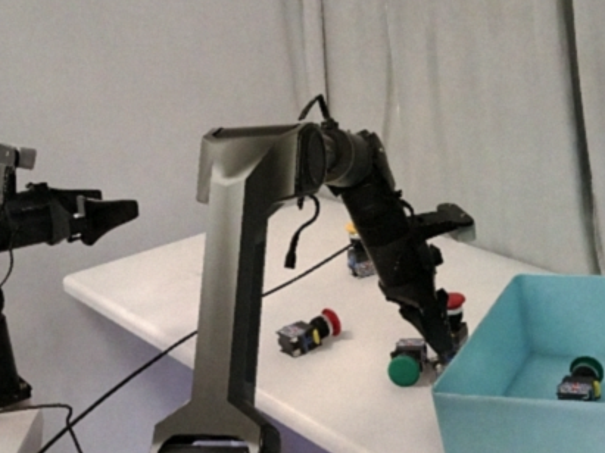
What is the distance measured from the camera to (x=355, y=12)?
193.0 centimetres

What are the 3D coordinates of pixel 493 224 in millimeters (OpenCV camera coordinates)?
(275, -3, 1798)

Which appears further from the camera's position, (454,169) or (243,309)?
(454,169)

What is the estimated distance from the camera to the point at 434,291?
4.310 ft

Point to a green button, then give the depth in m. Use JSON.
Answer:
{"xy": [408, 374], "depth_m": 1.437}

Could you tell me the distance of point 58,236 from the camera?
1.458m

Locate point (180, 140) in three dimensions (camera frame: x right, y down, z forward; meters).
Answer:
(-0.195, -0.138, 2.040)

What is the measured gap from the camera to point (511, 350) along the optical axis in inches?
56.18

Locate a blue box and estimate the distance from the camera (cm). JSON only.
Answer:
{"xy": [540, 336], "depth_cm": 147.3}

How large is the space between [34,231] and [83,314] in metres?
0.567

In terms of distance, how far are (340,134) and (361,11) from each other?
28.67 inches

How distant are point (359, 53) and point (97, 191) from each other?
562 mm

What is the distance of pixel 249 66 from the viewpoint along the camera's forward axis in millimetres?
2083

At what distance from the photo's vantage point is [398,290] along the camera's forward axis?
4.427ft

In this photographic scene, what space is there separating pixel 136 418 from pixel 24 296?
0.297 m

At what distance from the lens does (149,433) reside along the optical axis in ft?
6.940

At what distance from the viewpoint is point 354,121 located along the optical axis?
2018 millimetres

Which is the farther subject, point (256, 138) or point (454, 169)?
point (454, 169)

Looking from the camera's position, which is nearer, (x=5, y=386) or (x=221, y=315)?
(x=221, y=315)
